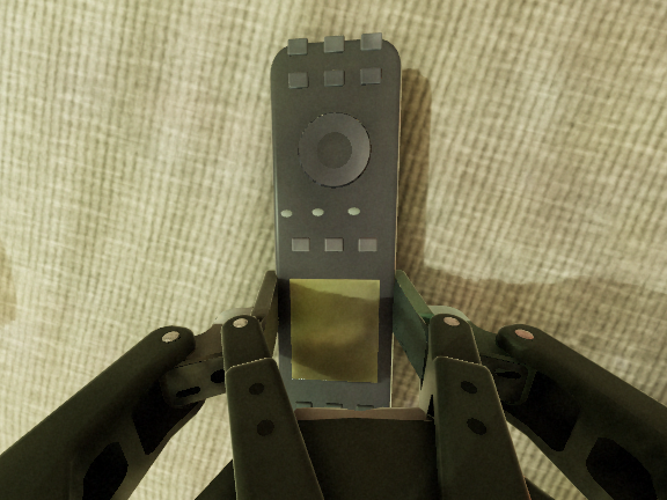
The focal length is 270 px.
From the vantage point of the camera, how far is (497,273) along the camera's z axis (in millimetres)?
146

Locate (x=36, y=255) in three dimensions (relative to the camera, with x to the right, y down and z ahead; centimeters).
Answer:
(-17.5, 0.3, 14.2)

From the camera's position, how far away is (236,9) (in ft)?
0.415

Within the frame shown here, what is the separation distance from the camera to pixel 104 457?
5.9 cm

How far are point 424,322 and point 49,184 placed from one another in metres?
0.204

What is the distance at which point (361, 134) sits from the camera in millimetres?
107

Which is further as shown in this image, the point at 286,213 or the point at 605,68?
the point at 605,68

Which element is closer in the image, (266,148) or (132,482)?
(132,482)

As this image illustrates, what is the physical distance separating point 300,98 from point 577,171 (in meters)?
0.134

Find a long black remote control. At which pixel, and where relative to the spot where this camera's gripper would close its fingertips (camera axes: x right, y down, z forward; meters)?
(331, 241), offset (0.000, -0.022, -0.021)

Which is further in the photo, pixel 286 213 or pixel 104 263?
pixel 104 263

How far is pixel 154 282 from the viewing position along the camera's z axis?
0.145 m

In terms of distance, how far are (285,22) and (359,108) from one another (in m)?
0.067

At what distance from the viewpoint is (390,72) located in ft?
0.344

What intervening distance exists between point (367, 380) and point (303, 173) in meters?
0.094

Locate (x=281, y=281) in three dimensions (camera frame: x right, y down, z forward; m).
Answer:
(-0.024, 0.014, 0.116)

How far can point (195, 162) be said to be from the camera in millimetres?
136

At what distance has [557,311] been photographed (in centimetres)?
14.9
